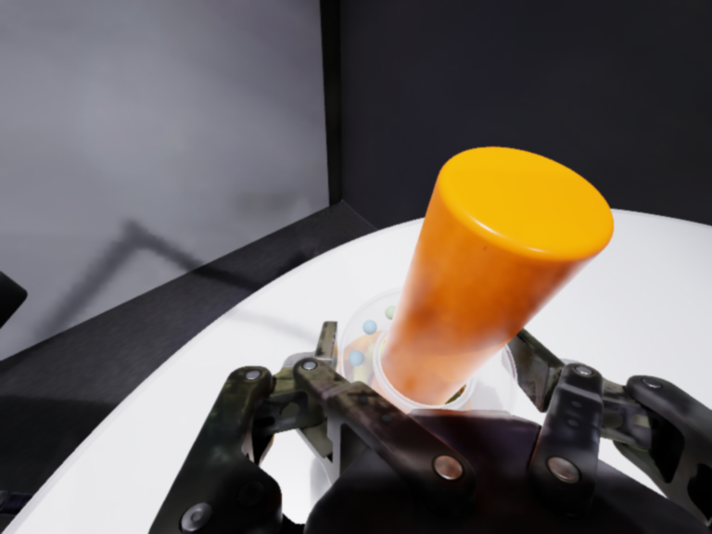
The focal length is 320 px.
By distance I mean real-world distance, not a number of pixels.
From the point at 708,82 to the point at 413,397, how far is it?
0.957 meters

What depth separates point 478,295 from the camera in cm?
7.5

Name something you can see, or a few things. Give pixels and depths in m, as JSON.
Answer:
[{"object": "orange rod", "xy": [490, 286], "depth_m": 0.072}]

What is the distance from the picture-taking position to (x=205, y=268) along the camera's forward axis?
66.46 inches

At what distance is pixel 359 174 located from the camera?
5.856 feet

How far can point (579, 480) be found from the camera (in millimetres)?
67

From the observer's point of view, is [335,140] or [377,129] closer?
[377,129]

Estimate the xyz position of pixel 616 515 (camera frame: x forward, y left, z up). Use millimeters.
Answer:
(66, -54, -52)

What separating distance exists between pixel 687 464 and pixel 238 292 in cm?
165.1

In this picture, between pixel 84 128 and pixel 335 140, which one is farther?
pixel 335 140

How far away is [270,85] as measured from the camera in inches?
53.03

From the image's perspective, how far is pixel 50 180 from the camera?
1.078 meters

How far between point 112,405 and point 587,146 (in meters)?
1.827

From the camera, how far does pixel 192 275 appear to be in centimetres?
165.4

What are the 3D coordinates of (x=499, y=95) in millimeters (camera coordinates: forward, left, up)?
(980, -441, 529)

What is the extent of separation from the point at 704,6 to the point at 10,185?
1.834 m

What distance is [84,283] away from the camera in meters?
1.362

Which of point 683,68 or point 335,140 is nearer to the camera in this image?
point 683,68
